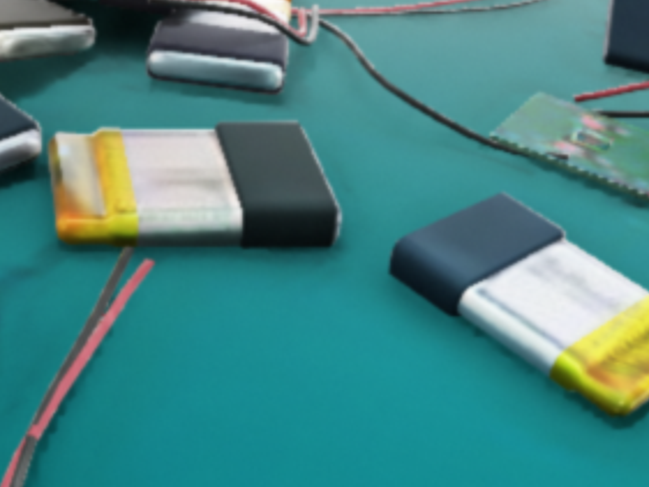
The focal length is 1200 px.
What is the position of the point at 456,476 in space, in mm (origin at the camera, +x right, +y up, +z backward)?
(12, -20, -107)

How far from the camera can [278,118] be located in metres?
0.16

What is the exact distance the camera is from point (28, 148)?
0.442 feet

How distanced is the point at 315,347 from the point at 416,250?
0.02m

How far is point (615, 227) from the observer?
14.8 cm

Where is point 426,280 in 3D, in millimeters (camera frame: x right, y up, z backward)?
(11, -4, -127)

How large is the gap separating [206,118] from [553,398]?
61 millimetres

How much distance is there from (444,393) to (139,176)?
0.04 meters

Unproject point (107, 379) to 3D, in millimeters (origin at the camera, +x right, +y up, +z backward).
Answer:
(-19, -12, -111)

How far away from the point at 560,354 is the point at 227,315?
0.108 feet

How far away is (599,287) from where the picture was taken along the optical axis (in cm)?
12.9

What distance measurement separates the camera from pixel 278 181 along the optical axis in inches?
5.26

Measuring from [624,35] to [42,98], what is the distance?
94mm

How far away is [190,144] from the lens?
140 millimetres

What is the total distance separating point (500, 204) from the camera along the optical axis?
138mm

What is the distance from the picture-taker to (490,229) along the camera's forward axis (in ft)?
0.44

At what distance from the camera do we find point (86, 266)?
124mm
